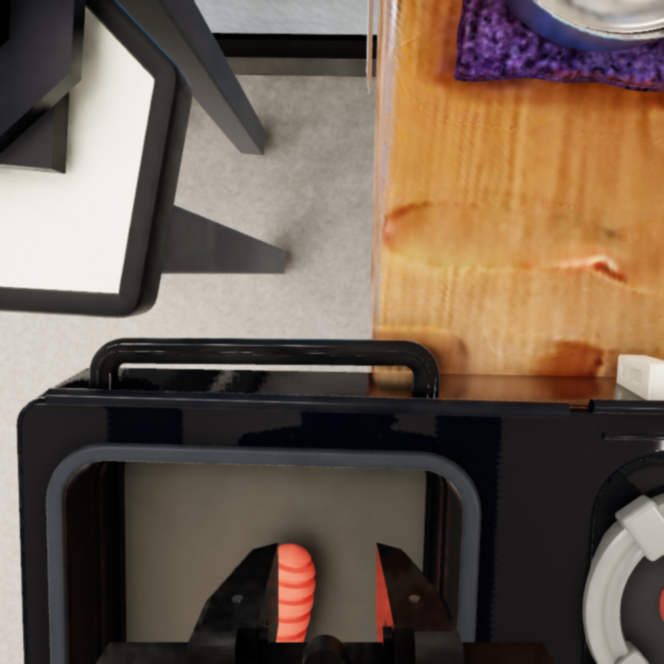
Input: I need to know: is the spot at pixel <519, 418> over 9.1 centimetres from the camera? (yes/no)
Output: yes
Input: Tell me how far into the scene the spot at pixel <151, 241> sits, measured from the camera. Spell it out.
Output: twenty-six centimetres
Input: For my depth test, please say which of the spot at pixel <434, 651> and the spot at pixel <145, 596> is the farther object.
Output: the spot at pixel <145, 596>
